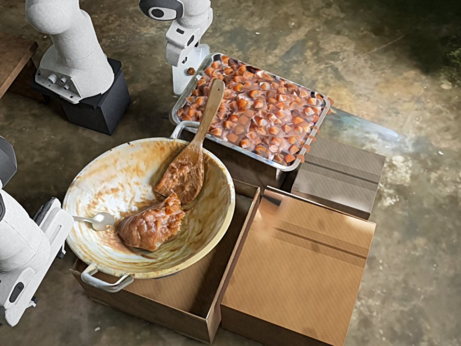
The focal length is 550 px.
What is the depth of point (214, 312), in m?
1.243
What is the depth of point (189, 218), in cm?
130.8
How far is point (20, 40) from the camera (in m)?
1.563
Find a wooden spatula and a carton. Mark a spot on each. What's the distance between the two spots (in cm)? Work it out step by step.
Wooden spatula: at (173, 181), depth ≈ 133.2 cm
Carton: at (308, 282), depth ≈ 121.6 cm
Offset across the image ≈ 38.0 cm
Depth offset = 133.2 - 121.6 = 11.6 cm
Total distance = sqrt(offset across the image^2 + depth offset^2) = sqrt(38.0^2 + 11.6^2) = 39.7 cm
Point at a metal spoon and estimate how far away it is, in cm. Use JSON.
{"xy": [102, 221], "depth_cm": 125.6}
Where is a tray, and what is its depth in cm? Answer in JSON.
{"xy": [208, 59], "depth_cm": 149.6}
